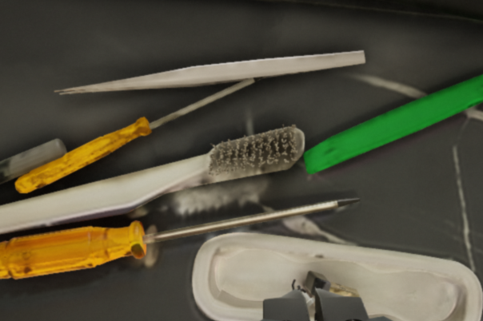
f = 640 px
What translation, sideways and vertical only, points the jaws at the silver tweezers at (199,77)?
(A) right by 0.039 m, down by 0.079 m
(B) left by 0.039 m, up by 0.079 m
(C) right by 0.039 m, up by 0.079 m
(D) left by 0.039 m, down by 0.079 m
B
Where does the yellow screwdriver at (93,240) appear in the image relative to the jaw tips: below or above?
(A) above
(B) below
A
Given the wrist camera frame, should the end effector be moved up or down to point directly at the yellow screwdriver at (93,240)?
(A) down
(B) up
B
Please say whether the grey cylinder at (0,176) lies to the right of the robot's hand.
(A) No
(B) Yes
A
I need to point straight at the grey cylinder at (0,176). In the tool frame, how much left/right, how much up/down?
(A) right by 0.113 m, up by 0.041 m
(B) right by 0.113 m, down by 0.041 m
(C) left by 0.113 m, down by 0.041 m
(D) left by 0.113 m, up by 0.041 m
D
